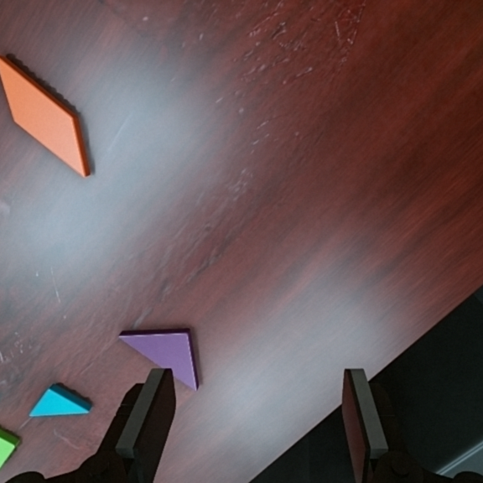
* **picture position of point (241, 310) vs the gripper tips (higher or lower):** Higher.
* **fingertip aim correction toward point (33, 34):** 0.174 metres to the left / 0.140 metres up.
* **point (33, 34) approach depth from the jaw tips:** 0.210 metres.
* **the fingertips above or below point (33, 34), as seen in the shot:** Below.
